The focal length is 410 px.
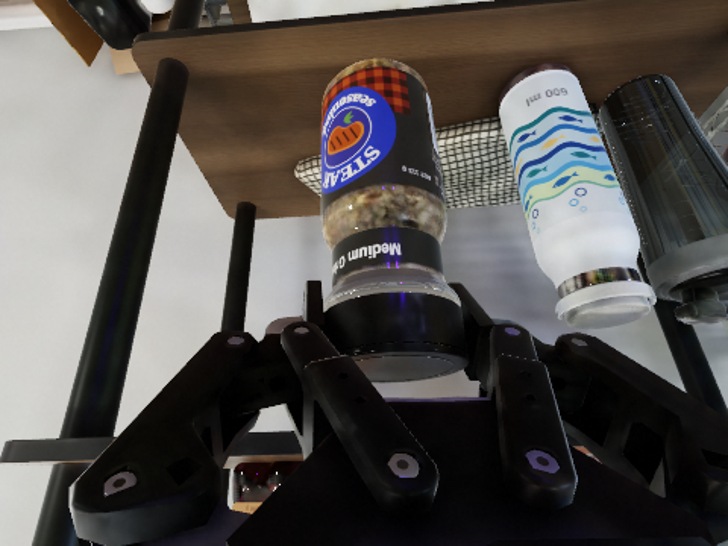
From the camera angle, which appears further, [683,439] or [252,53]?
[252,53]

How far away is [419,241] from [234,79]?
0.35 m

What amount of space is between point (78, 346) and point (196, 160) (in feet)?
1.28

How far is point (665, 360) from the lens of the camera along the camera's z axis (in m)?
0.61

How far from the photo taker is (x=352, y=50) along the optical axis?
0.39 meters

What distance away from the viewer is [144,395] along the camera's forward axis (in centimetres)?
61.5

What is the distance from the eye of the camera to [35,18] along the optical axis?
0.99m

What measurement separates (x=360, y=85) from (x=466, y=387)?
520 mm

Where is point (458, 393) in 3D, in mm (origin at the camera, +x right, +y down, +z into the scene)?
(137, 175, 602)

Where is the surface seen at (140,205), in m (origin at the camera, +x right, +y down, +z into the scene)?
(-0.173, -0.052, 0.310)

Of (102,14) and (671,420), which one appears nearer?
(671,420)

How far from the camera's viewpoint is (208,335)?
65.0cm

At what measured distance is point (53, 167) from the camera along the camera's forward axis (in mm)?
804

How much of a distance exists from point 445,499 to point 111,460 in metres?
0.06

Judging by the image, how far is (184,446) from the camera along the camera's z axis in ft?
0.25

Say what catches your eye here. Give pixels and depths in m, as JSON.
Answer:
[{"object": "spice bottle", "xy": [389, 126], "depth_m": 0.161}, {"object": "white water bottle", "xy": [543, 106], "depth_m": 0.384}, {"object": "dark grey shaker bottle", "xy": [671, 150], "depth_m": 0.384}]

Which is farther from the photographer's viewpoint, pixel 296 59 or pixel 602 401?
pixel 296 59

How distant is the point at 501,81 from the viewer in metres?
0.43
